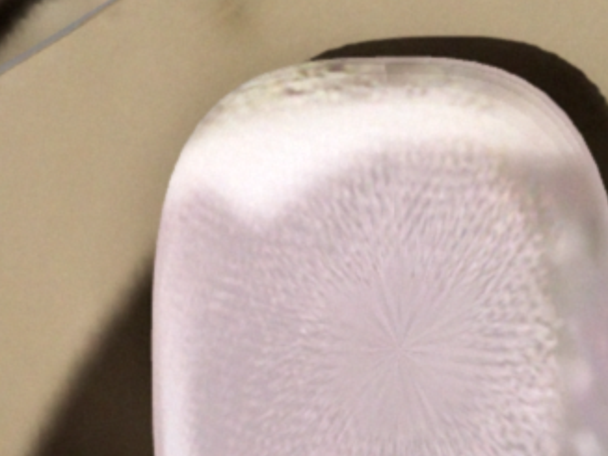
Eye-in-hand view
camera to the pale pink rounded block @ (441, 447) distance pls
approx. 11.4 centimeters
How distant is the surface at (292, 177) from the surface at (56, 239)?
approx. 3.9 centimeters
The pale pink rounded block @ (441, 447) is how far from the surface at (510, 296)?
approx. 1.6 centimeters
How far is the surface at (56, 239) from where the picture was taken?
approx. 14.6 centimeters
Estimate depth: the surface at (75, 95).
approx. 14.9 centimeters
